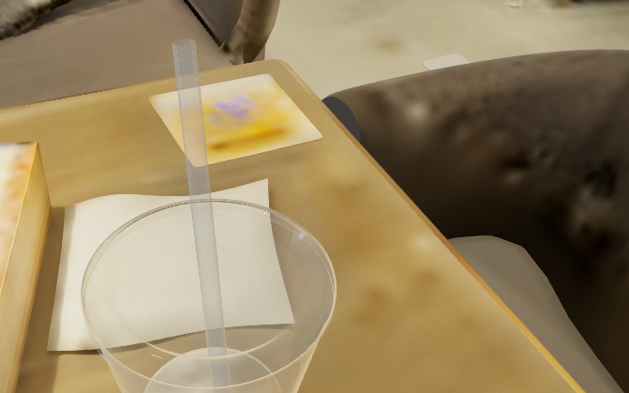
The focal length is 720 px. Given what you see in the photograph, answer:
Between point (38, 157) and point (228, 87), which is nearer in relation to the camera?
point (38, 157)

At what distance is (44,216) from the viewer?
1.434 feet

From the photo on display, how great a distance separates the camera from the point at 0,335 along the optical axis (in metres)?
0.333

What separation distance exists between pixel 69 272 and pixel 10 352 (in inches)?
2.80

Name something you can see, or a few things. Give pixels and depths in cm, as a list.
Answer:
- clear drinking straw (210, 257): 28.0 cm
- yellow flat rectangle (248, 114): 56.2 cm

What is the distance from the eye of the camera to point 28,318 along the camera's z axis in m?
0.390

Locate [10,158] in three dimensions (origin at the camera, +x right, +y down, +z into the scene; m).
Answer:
(-0.174, -0.021, 0.411)

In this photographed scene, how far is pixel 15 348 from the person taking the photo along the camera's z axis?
36.0 cm

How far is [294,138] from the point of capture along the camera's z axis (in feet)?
1.782

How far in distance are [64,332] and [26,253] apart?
0.047 metres

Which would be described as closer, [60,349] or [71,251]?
[60,349]

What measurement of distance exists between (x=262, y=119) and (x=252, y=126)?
0.012 metres

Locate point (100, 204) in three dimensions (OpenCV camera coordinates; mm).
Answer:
(-134, 5, 452)

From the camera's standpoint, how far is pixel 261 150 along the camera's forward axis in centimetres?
52.8

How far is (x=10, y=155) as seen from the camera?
0.414 m

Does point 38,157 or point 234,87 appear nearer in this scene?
point 38,157

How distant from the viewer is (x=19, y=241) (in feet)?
1.224

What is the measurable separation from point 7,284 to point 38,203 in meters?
0.086
